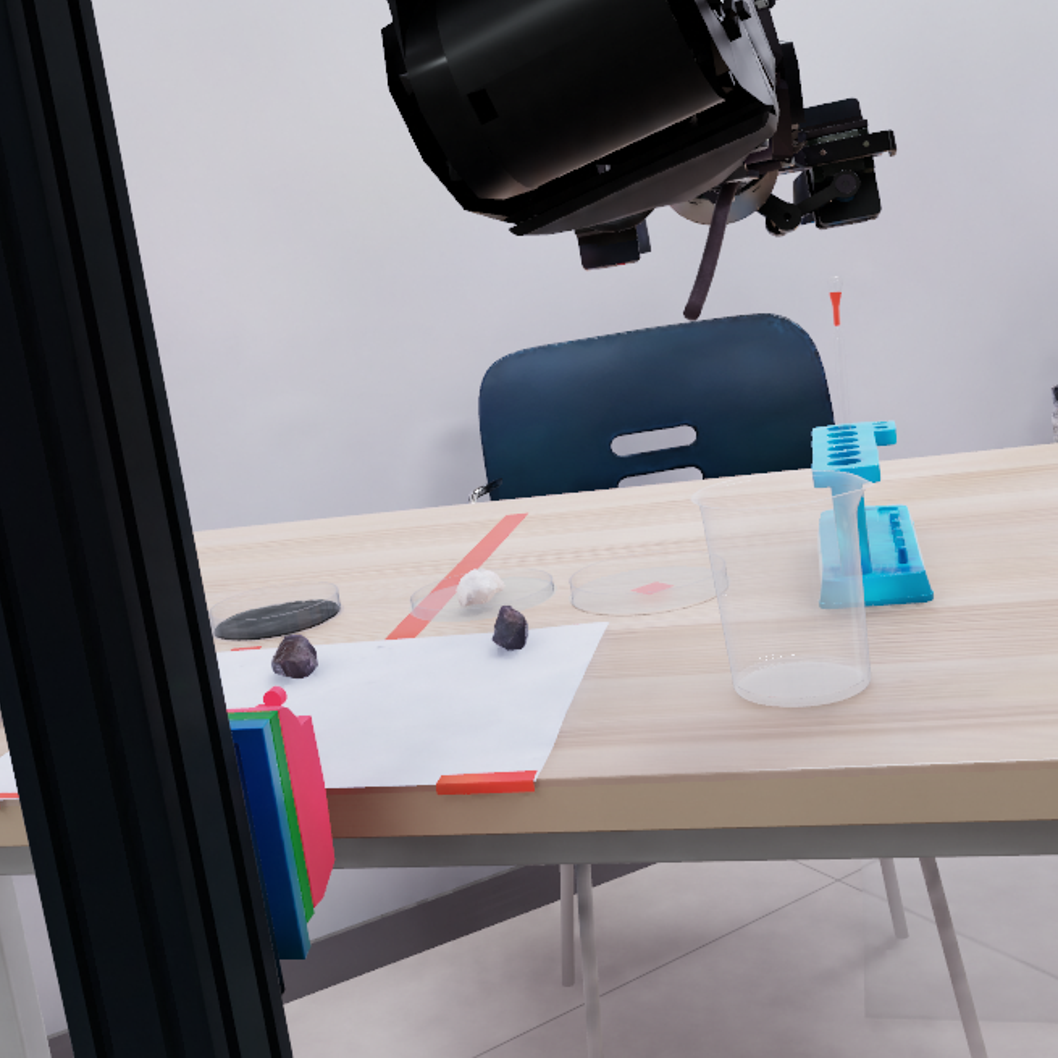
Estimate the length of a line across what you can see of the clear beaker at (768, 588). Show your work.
Physical size ≈ 6.4 cm
Edge pixels: (715, 588), (862, 588)
Size in pixels = 862 - 715 = 147 px
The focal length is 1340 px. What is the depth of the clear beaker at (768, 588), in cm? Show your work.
Depth = focal length * physical size / size in pixels = 1340 * 6.4 / 147 = 58.3 cm
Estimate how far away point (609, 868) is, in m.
2.024
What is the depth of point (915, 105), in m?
2.174
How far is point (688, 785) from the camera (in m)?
0.548
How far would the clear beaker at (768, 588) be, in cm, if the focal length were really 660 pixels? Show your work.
Depth = focal length * physical size / size in pixels = 660 * 6.4 / 147 = 28.7 cm
